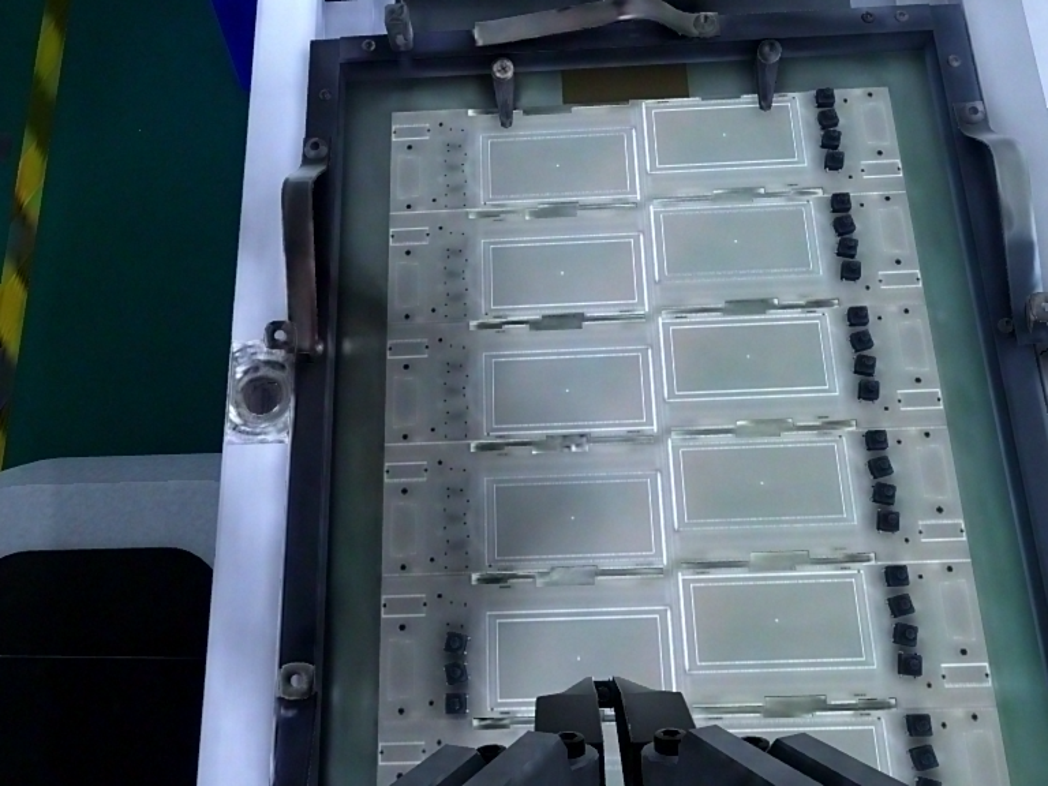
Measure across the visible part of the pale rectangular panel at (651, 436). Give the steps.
Actual size ≈ 18.7 cm
Edge pixels: (384, 436), (949, 436)
Apparent size = 949 - 384 = 565 px
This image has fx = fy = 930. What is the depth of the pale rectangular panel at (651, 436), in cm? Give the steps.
Distance = focal length · actual size / apparent size = 930 · 18.7 / 565 = 30.8 cm
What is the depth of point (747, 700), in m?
0.284
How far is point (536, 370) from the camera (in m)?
0.321
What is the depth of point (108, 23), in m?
1.289
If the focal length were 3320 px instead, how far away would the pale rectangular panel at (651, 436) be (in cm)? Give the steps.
Distance = focal length · actual size / apparent size = 3320 · 18.7 / 565 = 109.9 cm
